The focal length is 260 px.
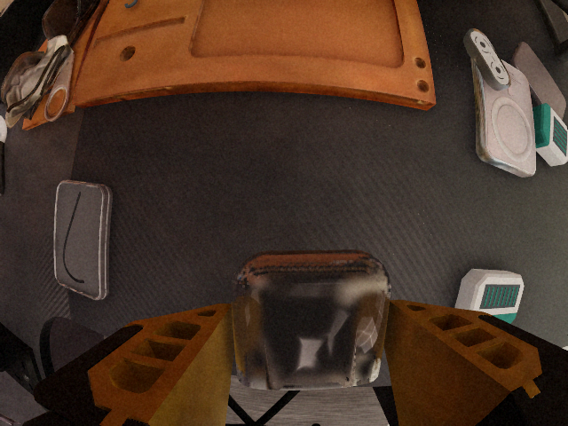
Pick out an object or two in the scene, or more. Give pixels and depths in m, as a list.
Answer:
- white magnetic power bank (508, 122): 0.136 m
- grey rectangular case (82, 267): 0.152 m

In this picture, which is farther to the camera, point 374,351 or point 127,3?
point 127,3

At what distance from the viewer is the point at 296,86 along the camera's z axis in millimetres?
145

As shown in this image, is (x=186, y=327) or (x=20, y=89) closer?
(x=186, y=327)

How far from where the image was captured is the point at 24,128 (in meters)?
0.154

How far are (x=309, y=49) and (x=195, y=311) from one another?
16.2 centimetres

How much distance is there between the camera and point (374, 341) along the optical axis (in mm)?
74

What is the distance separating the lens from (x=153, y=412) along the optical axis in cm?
2.8

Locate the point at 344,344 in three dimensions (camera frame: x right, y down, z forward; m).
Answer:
(0.019, 0.042, 0.073)

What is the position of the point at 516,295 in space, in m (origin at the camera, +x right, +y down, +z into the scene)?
(0.175, 0.062, 0.130)

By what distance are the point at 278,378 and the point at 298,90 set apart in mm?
154

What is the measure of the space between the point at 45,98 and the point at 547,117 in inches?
18.10

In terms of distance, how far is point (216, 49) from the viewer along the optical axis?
0.479 feet

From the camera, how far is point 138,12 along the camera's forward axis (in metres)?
0.142

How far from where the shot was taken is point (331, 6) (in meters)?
0.143

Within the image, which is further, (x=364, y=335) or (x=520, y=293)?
(x=520, y=293)

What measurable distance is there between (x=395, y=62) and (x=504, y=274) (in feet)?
0.554

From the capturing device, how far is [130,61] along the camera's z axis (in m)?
0.143
